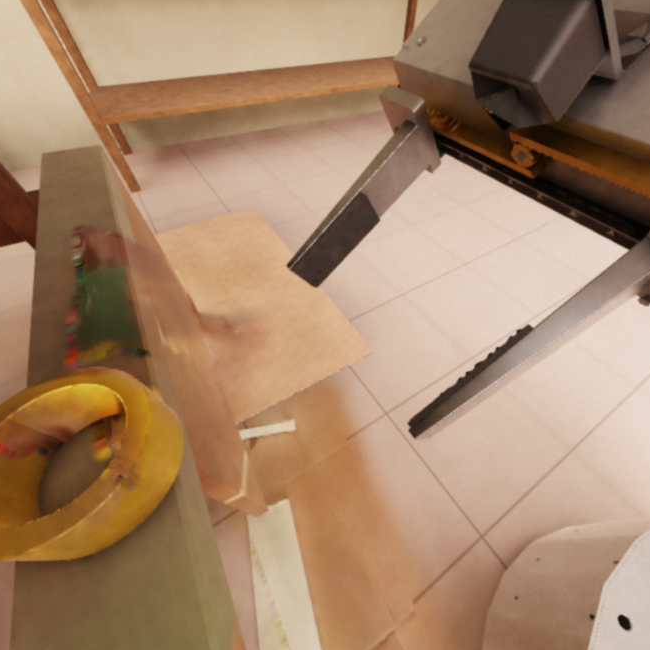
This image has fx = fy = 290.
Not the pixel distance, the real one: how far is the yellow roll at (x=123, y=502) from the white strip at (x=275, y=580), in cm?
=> about 47.7 cm
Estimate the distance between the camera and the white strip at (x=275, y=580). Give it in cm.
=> about 47.1 cm
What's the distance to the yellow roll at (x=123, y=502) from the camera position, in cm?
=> about 15.5 cm
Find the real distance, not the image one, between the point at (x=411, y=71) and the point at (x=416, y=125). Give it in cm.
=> about 2.4 cm
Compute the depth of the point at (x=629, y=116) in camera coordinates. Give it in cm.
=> about 7.9 cm
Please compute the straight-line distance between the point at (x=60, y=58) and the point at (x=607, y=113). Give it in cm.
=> about 162.8 cm
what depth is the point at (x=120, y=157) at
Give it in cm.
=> about 134.5 cm
